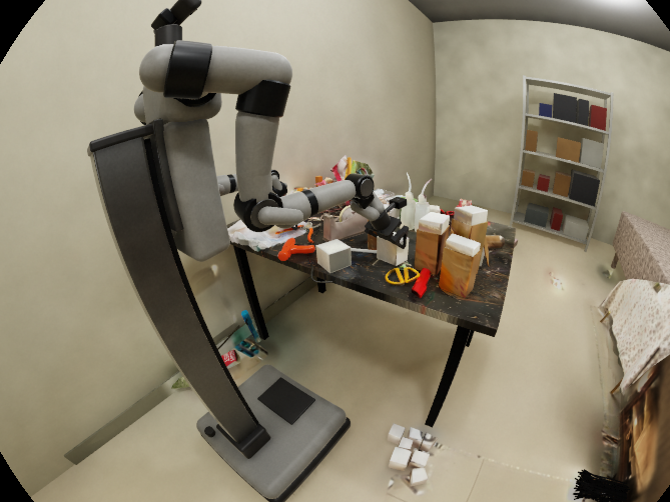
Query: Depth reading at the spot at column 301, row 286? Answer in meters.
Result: Roughly 1.92 m from the viewpoint.
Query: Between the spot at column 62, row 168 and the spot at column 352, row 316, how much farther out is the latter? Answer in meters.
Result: 1.10 m farther.
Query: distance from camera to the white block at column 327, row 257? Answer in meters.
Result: Depth: 0.82 m.
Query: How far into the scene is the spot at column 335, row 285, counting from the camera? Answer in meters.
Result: I'd estimate 2.04 m.
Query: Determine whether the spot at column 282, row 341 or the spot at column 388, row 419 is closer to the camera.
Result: The spot at column 388, row 419 is closest.
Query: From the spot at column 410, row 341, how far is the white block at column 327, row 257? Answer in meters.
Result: Just about 0.94 m.
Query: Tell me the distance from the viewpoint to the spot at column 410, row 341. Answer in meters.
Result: Looks like 1.47 m.
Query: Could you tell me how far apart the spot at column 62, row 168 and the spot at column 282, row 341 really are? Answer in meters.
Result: approx 1.44 m
